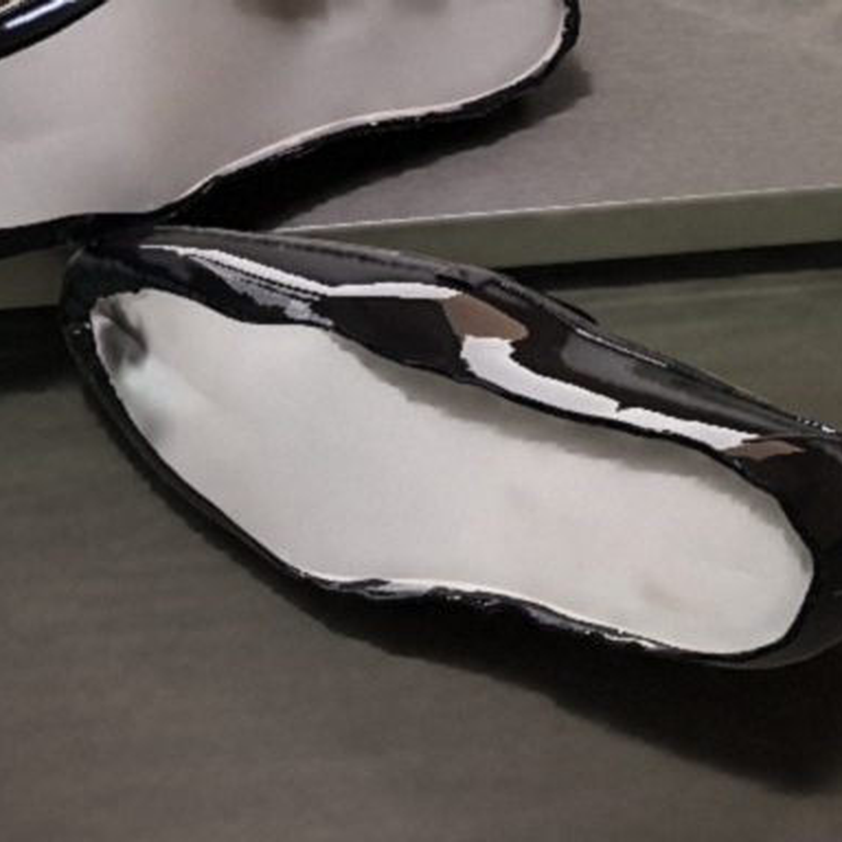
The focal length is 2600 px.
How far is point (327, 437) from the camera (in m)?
0.725
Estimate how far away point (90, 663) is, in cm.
74.3
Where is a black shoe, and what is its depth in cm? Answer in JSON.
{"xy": [382, 376], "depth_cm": 71.4}
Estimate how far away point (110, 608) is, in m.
0.758
